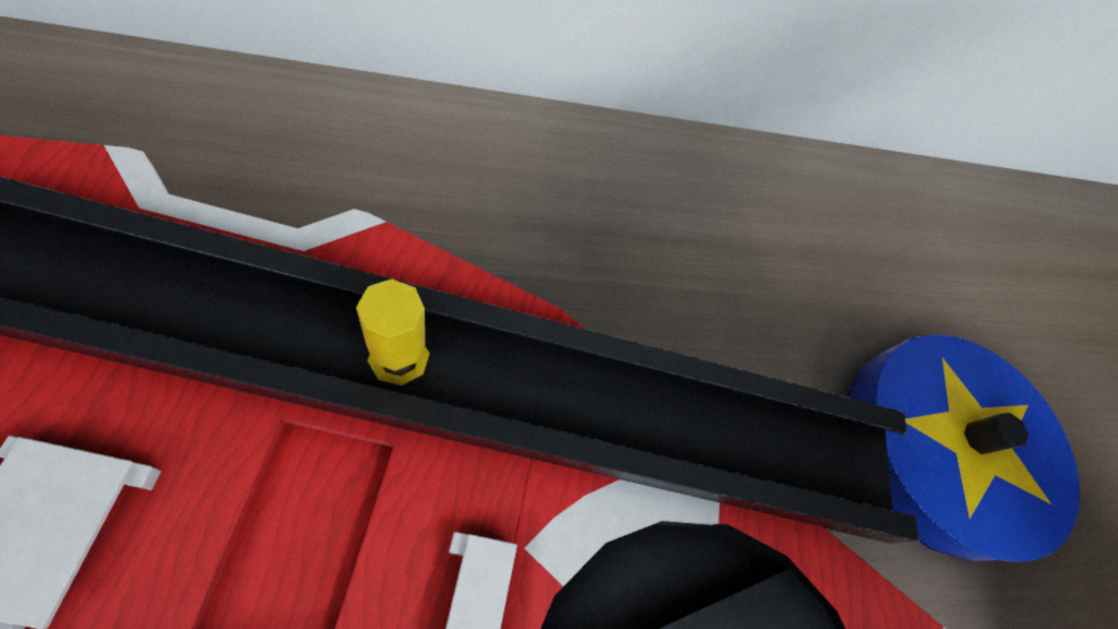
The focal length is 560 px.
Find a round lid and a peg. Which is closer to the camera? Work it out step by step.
Round lid: at (997, 486), depth ~ 30.9 cm
Peg: at (388, 327), depth ~ 14.4 cm
Comparison: 14.4 < 30.9
Answer: peg
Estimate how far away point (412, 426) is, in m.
0.167
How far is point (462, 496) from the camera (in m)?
0.167
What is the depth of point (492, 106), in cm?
39.1
